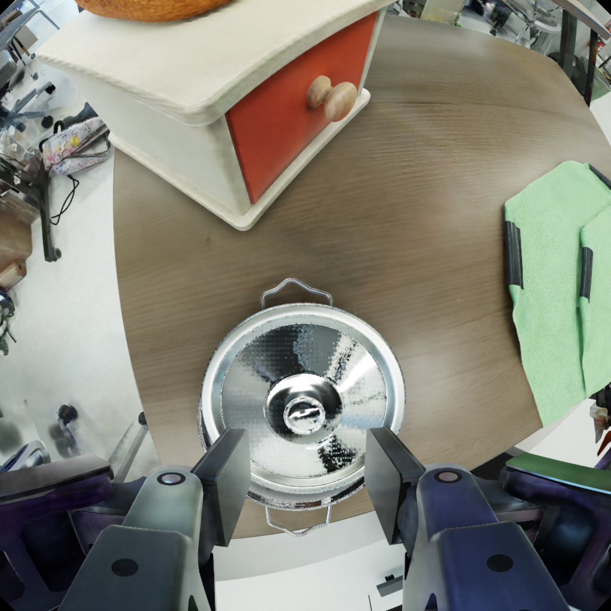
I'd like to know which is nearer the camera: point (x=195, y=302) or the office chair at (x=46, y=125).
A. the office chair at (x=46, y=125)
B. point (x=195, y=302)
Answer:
B.
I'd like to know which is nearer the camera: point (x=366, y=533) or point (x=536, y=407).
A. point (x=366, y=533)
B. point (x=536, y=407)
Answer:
B.
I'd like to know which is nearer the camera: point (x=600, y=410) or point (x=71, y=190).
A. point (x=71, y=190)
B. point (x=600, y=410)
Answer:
B.
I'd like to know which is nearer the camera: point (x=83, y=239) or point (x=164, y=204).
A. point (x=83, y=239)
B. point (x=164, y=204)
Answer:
B.
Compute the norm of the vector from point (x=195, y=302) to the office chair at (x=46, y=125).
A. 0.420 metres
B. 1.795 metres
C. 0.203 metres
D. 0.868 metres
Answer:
B.
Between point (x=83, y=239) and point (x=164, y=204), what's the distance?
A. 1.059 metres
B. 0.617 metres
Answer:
A.
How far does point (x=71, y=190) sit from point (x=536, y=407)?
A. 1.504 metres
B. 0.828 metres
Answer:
A.
